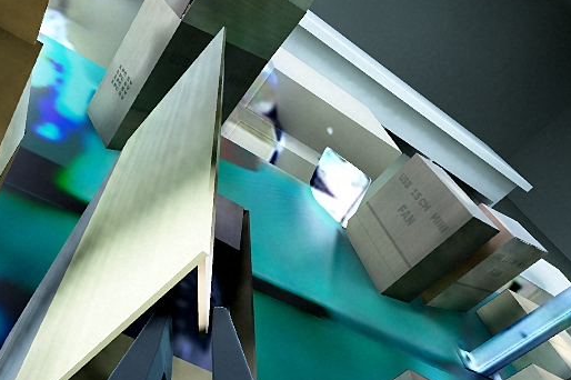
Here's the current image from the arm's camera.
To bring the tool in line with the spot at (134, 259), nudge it left.
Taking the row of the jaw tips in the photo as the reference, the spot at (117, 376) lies below it.
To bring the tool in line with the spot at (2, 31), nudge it left.
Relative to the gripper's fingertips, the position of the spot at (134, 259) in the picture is higher.
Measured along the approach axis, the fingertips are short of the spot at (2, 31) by 3.0 centimeters.
